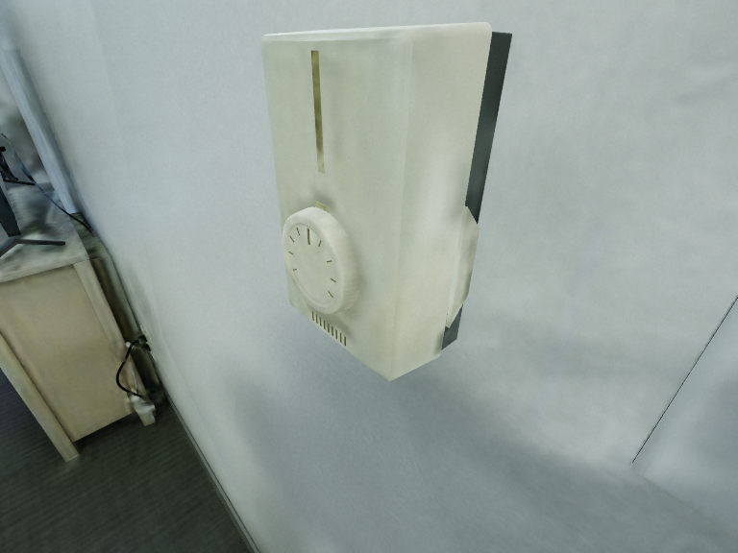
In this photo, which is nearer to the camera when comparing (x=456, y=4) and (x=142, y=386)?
(x=456, y=4)

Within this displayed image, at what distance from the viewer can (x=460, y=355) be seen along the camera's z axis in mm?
163

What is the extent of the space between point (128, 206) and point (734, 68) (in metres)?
0.770

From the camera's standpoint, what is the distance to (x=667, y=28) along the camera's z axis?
81mm

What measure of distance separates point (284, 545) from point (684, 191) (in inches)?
31.21

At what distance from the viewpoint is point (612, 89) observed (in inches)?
3.60

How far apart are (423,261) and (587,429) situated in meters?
0.083

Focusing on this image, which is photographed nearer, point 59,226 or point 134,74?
point 134,74

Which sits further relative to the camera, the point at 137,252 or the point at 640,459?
the point at 137,252

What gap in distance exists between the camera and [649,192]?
9.3cm

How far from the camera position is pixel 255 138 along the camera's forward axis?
233 mm

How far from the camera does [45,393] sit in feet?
3.931

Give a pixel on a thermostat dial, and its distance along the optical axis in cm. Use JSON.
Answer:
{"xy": [331, 282], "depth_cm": 12.8}

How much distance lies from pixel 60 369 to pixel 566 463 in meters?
1.521

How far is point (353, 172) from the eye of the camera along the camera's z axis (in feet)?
0.360

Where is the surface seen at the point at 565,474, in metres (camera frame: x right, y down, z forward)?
(0.075, 0.076, 0.143)

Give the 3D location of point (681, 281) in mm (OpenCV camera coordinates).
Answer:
(79, 1, 94)

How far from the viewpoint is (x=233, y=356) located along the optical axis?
0.461m
